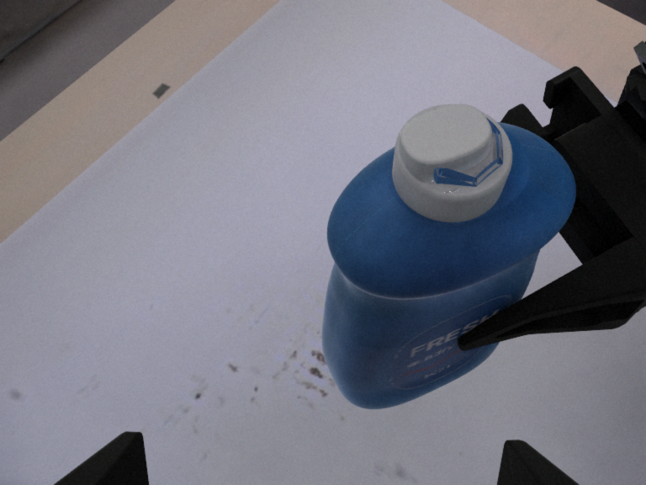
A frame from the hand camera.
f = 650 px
[request] left or right to line up w/ the blue plastic bottle @ (369, 348)?
[reply] Right.
[request] if the hand moves 300 millimetres straight ahead, does it still fall short of the blue plastic bottle @ (369, 348)
[reply] No.
[request] Is moving up or moving down in the wrist cam view what aims the gripper at the spot at pixel (410, 188)?
[reply] Up.
[request] The spot at pixel (446, 380) is on the left or the right of the end effector?
[reply] Right.
